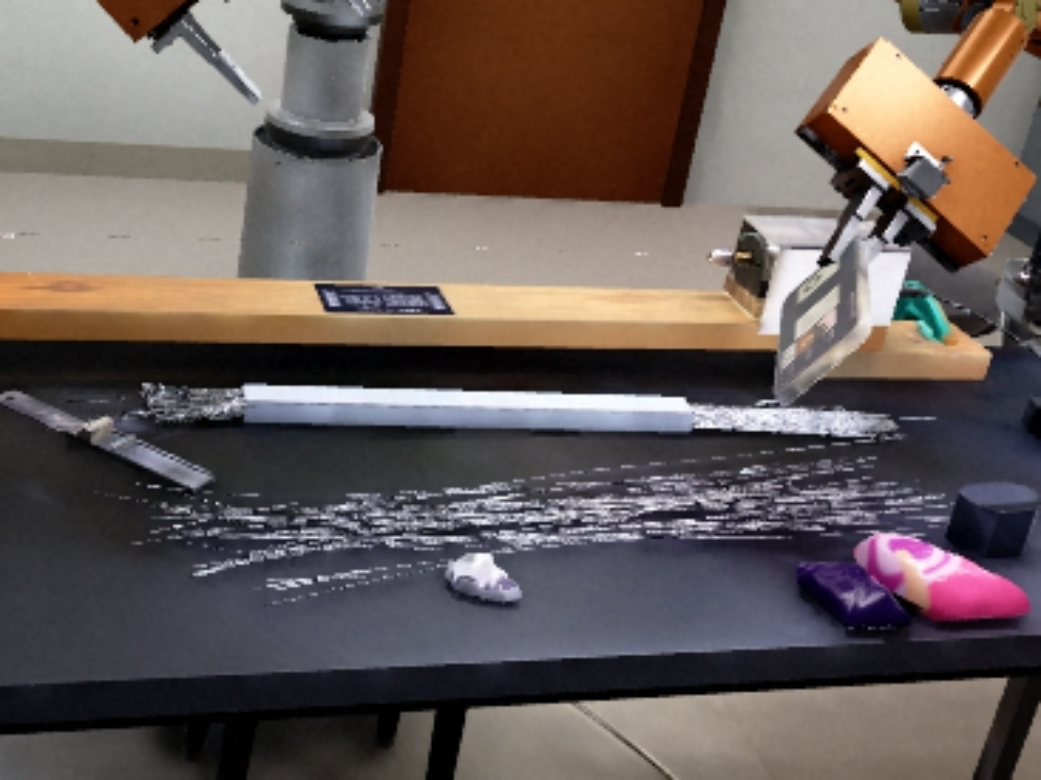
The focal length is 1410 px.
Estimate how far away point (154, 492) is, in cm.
87.4
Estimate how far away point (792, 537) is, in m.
0.920
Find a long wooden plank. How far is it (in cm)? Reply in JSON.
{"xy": [43, 302], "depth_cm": 99.1}
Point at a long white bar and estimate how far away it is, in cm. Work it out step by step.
Pixel: (492, 407)
Opposite edges: (244, 403), (694, 416)
Size in the image = √((694 - 244)² + (416 - 403)²) = 450 px
Physical size ≈ 33.1 cm
Distance = focal length · physical size / size in the image = 1410 · 33.1 / 450 = 103.7 cm
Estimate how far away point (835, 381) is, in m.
1.167
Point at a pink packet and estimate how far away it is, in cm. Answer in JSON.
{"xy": [900, 560], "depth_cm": 87.2}
